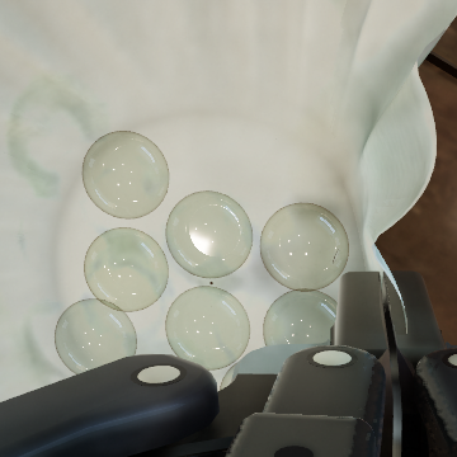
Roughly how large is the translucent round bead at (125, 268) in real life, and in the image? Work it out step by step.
True size ≈ 1.8 cm
Edges: (95, 238), (157, 300)
Apparent size = √((157 − 95)² + (300 − 238)²) = 88 px
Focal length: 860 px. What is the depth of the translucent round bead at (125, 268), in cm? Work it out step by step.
Depth = focal length × true size ÷ apparent size = 860 × 1.8 ÷ 88 = 17.6 cm
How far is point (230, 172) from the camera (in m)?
0.18
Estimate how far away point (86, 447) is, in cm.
8.0
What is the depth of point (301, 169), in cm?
17.3
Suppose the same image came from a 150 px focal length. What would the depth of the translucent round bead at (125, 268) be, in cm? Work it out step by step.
Depth = focal length × true size ÷ apparent size = 150 × 1.8 ÷ 88 = 3.1 cm
